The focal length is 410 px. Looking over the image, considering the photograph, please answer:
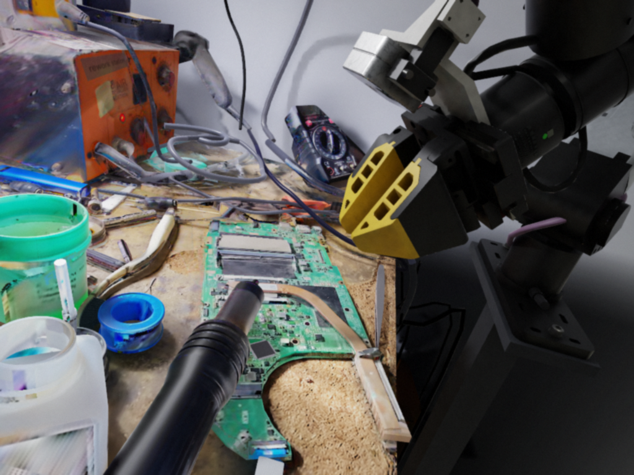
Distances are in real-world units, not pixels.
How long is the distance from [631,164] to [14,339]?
1.490 feet

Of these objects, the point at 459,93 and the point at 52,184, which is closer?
the point at 459,93

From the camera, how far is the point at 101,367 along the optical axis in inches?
7.41

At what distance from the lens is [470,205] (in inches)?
10.01

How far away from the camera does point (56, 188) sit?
1.355 feet

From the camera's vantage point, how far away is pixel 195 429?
19.2 centimetres

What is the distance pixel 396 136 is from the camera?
0.278 m

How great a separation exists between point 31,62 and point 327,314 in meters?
0.372

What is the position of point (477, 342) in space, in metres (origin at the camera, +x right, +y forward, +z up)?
(0.189, 0.486, -0.123)

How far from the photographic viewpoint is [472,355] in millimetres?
490

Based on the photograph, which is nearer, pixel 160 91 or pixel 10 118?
pixel 10 118

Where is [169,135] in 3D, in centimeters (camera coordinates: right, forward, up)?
(-20.5, 57.5, 14.2)

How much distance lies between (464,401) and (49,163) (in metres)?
0.550

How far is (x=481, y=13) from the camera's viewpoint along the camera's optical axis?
0.201 meters

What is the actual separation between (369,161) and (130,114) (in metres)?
0.334

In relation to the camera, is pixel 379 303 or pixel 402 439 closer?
pixel 402 439

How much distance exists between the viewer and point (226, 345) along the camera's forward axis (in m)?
0.233
